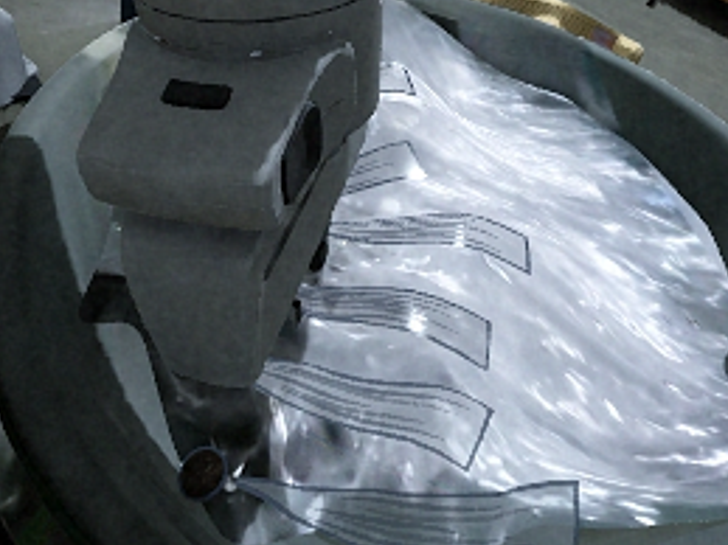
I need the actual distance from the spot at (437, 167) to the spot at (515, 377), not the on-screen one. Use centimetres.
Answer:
18.7 cm or so.
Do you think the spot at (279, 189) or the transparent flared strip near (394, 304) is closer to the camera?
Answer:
The spot at (279, 189).
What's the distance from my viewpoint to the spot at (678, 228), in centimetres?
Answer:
I'd say 43.8 cm.
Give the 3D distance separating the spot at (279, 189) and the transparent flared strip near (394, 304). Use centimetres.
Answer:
Close to 15.3 cm.
